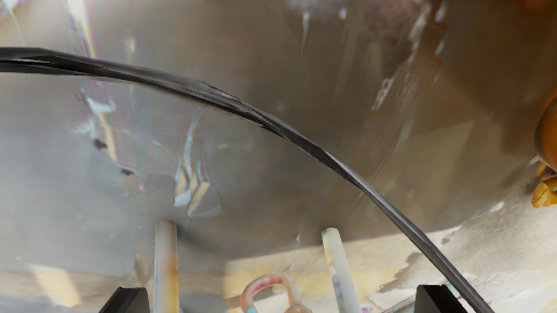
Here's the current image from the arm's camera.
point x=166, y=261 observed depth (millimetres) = 213
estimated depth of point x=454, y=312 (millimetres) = 70
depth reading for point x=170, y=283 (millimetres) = 201
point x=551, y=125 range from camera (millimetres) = 221
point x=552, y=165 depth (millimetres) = 234
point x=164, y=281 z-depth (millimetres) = 201
